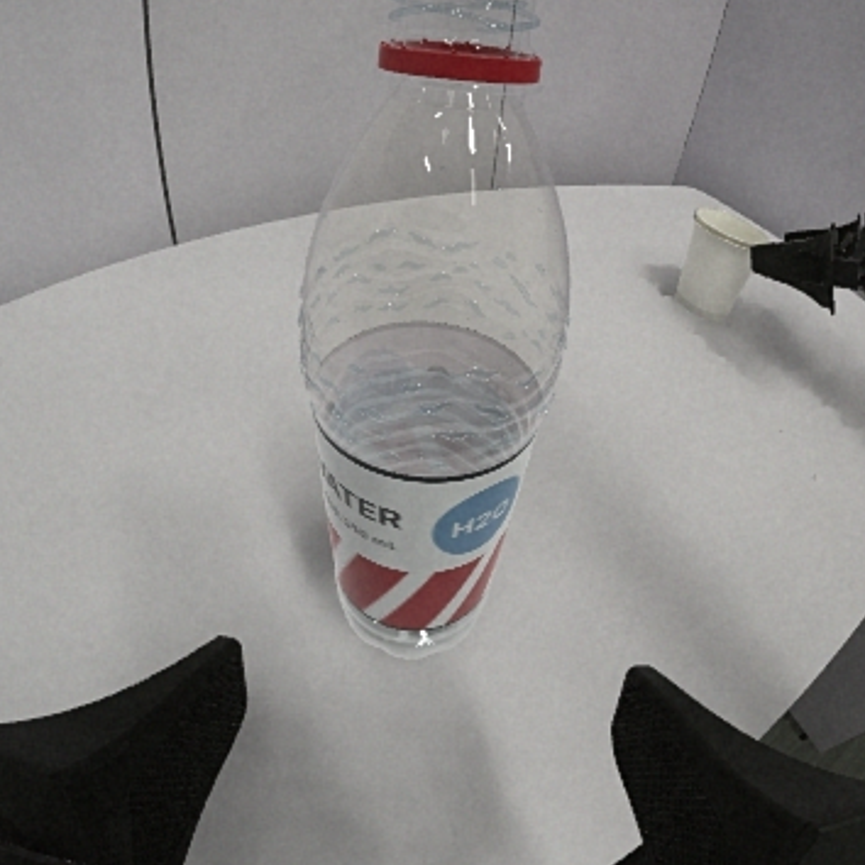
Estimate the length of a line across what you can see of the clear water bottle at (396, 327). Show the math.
True size ≈ 5.7 cm
Opposite edges: (300, 327), (566, 327)
Size in the image = 566 − 300 = 266 px
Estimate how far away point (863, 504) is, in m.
0.309
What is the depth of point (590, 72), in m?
0.568
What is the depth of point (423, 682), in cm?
21.5
